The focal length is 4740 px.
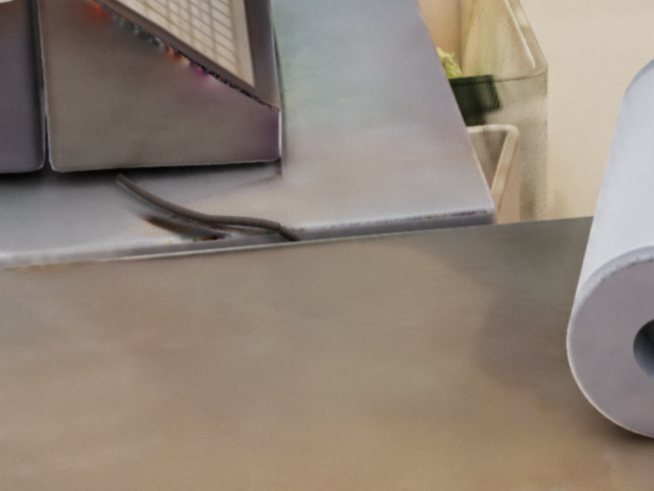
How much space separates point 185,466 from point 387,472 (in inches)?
4.04

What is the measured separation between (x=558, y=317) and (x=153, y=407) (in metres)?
0.228

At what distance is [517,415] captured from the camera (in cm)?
241.4

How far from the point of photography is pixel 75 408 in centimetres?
244.9

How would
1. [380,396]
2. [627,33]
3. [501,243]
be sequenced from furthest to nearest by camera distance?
[627,33] → [501,243] → [380,396]

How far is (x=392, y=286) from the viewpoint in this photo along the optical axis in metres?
2.563

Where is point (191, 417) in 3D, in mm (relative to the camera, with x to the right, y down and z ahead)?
(-69, 88, 2432)

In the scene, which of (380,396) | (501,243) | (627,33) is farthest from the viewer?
(627,33)

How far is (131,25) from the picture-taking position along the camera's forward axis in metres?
2.672

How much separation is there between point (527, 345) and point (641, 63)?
2462 millimetres

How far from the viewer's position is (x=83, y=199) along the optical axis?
2691 mm

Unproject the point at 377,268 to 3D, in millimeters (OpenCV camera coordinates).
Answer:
(28, 12, 2586)

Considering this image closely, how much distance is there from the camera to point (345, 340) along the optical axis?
2506 mm

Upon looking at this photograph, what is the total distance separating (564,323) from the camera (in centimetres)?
251.0

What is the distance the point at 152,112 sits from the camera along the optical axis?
8.832ft

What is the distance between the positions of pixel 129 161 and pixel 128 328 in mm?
193

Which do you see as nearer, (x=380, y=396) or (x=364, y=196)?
(x=380, y=396)

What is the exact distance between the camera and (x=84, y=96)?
8.803 feet

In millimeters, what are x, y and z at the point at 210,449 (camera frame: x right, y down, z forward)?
(-59, 103, 2398)

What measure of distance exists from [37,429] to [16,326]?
0.126 m

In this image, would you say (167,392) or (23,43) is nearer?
(167,392)

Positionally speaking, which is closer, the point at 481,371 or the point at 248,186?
the point at 481,371

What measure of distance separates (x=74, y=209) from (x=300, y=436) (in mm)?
323
